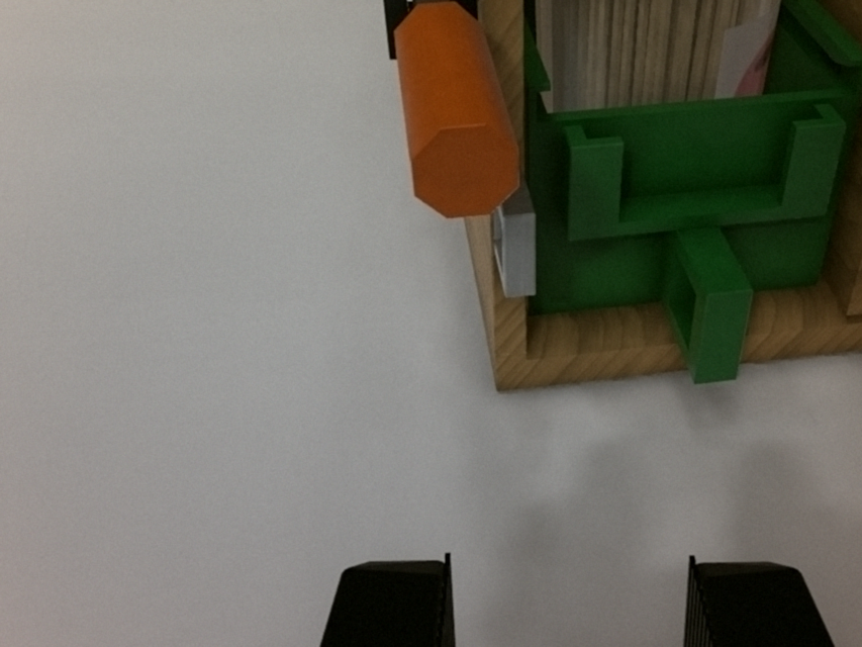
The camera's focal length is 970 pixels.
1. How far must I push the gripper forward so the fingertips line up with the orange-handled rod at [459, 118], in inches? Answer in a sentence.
The fingertips would draw even with the orange-handled rod at [459, 118] after a forward move of 1.5 inches.
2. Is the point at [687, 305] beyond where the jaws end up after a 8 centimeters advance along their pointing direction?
yes
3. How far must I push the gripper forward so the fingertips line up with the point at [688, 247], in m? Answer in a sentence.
The axial distance from the jaws to the point at [688, 247] is 0.093 meters.
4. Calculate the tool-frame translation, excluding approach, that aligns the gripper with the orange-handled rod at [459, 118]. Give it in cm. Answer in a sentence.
To line the gripper up with the orange-handled rod at [459, 118] in its own frame, it should move 1.1 centimeters left and 3.5 centimeters up.
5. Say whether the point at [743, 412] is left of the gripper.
no
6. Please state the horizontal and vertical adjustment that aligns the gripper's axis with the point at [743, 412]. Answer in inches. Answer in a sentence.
To line the gripper up with the point at [743, 412] in its own frame, it should move 1.5 inches right and 1.3 inches down.
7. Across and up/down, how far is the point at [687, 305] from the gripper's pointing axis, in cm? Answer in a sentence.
The sideways and vertical offset from the gripper's axis to the point at [687, 305] is 2.8 centimeters right and 1.4 centimeters down.
